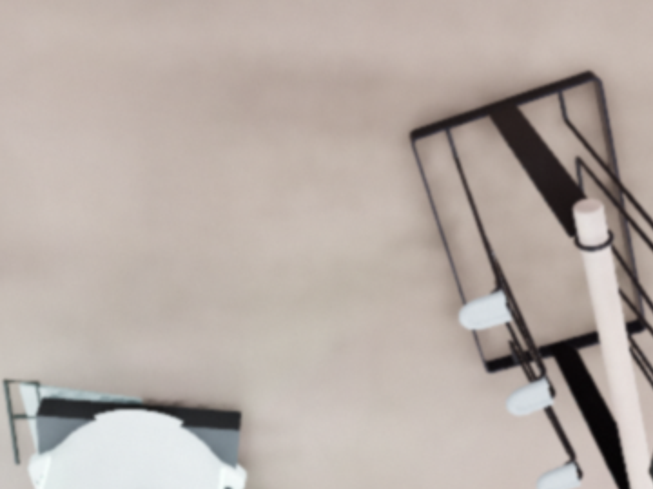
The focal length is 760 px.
For the arm to point straight at the cup holder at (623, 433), its up/down shift in the gripper's own frame is 10.7 inches down.
The horizontal offset in the image from the tool tip to the cup holder is 7.7 inches to the right.
For the fingertips to be even with the cup holder, the arm must advance 10.2 inches.
